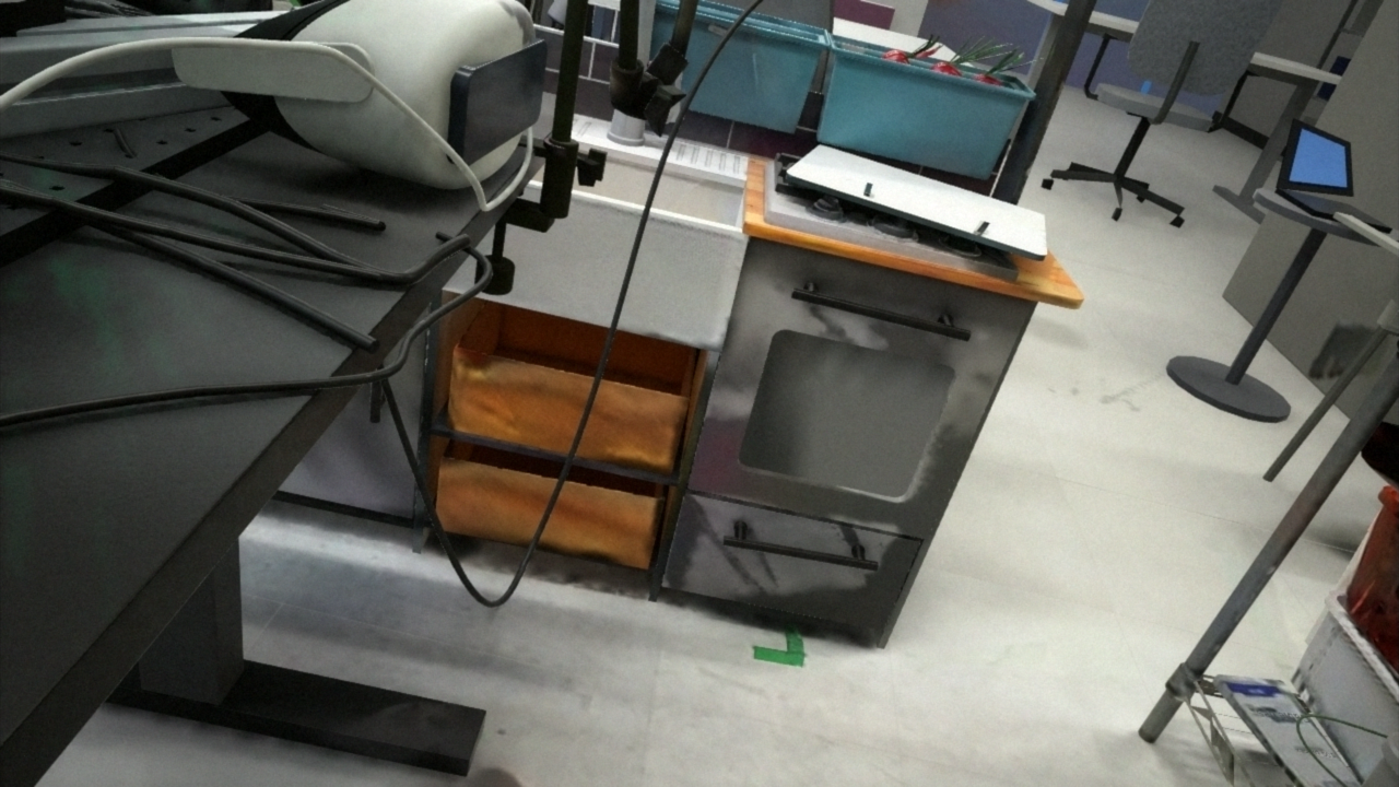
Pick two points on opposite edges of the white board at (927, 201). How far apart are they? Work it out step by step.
Actual span ≈ 29.7 cm
Opposite edges: (799, 161), (1045, 239)
Apparent span = sqrt((1045 - 799)^2 + (239 - 161)^2) = 258 px
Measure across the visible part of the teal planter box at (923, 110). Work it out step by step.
Actual span ≈ 24.7 cm
Opposite edges: (823, 87), (1011, 131)
Apparent span = sqrt((1011 - 823)^2 + (131 - 87)^2) = 193 px
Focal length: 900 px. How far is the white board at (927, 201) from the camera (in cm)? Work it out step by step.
Depth = focal length * actual span / apparent span = 900 * 29.7 / 258 = 103.6 cm
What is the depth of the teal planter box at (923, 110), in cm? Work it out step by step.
Depth = focal length * actual span / apparent span = 900 * 24.7 / 193 = 115.2 cm
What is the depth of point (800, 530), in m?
1.190
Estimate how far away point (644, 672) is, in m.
1.160
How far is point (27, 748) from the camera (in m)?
0.195
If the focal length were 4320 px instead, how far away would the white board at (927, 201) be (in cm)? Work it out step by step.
Depth = focal length * actual span / apparent span = 4320 * 29.7 / 258 = 497.3 cm
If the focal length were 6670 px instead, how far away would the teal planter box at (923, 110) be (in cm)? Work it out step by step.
Depth = focal length * actual span / apparent span = 6670 * 24.7 / 193 = 853.6 cm
